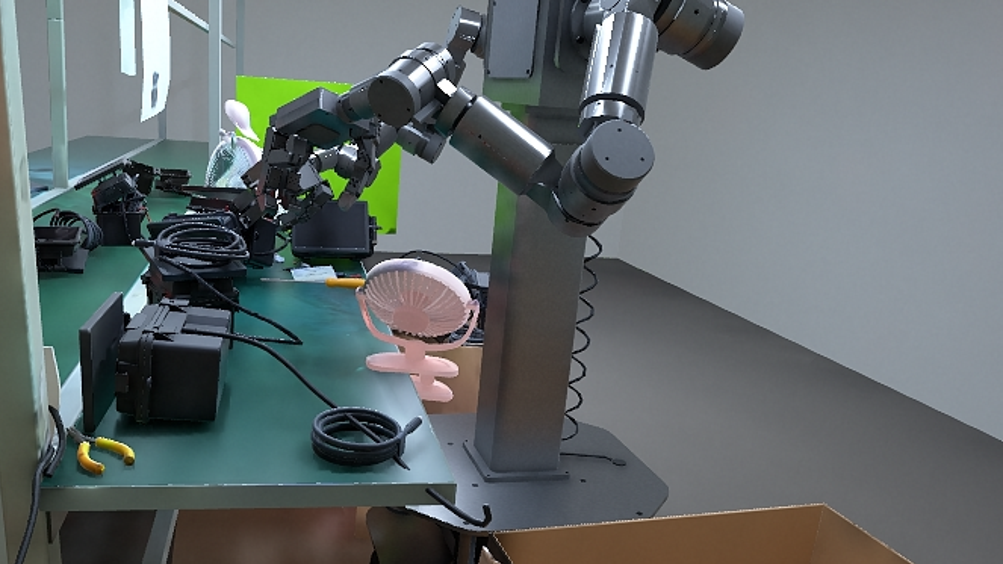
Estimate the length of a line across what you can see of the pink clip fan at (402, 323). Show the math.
Real size ≈ 15.7 cm
Opposite edges: (361, 310), (464, 343)
Size in the image = sqrt((464 - 361)^2 + (343 - 310)^2) = 108 px
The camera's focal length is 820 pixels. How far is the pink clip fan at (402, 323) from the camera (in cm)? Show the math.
Depth = focal length * real size / size in the image = 820 * 15.7 / 108 = 119.2 cm
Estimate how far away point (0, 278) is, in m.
0.739
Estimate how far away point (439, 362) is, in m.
1.204
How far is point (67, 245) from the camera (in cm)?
154.0
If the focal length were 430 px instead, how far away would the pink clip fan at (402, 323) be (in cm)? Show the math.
Depth = focal length * real size / size in the image = 430 * 15.7 / 108 = 62.5 cm
